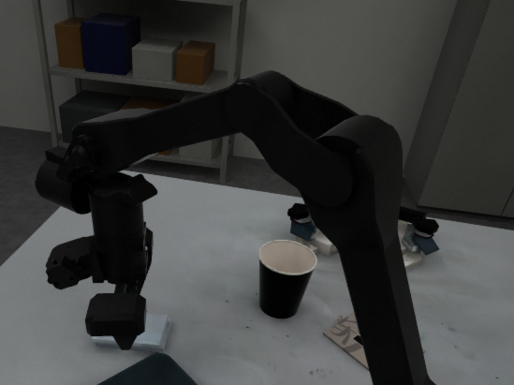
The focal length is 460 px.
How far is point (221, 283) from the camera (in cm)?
78.1
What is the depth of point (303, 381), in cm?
62.2
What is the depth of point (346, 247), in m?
0.349
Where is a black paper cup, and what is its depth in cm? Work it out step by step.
Location: (288, 285)
Edge pixels: (287, 240), (287, 318)
Size in pixels = 318 − 240 = 78 px
Actual size ≈ 12.2 cm
Distance = focal length × actual size ÷ size in pixels = 460 × 12.2 ÷ 78 = 71.9 cm
